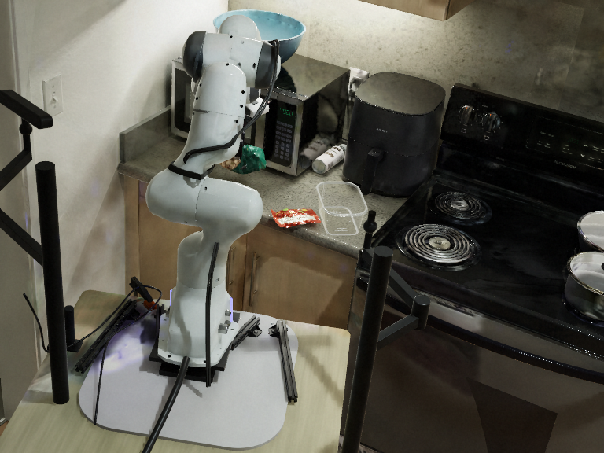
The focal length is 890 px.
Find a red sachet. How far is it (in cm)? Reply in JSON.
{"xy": [289, 215], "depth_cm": 255.3}
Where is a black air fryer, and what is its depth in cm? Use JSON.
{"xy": [399, 136], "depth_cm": 262.7}
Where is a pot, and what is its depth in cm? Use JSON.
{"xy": [577, 298], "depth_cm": 218.4}
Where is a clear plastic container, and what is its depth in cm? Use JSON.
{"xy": [351, 198], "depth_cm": 263.7}
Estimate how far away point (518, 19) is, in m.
2.589
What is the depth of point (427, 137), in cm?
265.4
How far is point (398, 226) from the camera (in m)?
2.504
